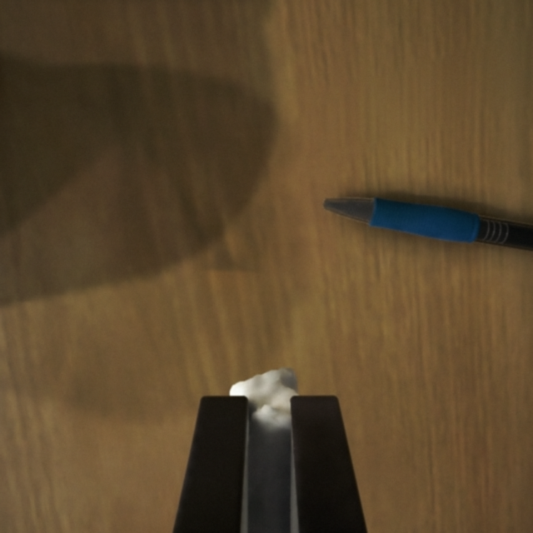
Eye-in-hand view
Measured at the fingertips, my distance to the blue pen is 12.5 centimetres.
